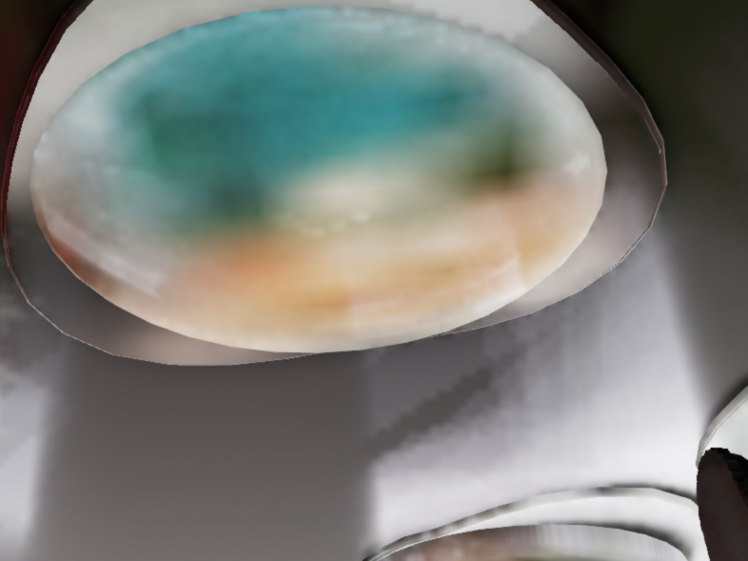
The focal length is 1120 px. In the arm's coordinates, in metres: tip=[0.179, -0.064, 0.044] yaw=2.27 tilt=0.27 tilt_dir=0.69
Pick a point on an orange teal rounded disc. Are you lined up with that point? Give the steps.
Orange teal rounded disc: at (401, 92)
Going straight down, the gripper lands at: (334, 260)
Gap right in the picture ~ 0.005 m
Gap up in the picture ~ 0.023 m
Picture right, in the arm's axes = (cos(yaw), sin(yaw)) = (cos(2.27), sin(2.27)) = (-0.644, 0.765)
Picture up, in the arm's axes = (-sin(yaw), cos(yaw)) = (-0.765, -0.644)
Move = gap right * picture right + gap up * picture up = 0.005 * (-0.644, 0.765) + 0.023 * (-0.765, -0.644) = (-0.021, -0.011) m
Goal = tip + move = (0.179, -0.064) + (-0.021, -0.011) = (0.158, -0.075) m
Distance to move = sqrt((-0.021)**2 + (-0.011)**2) = 0.024 m
Lined up (within 0.02 m)? 0.024 >= 0.02, so no
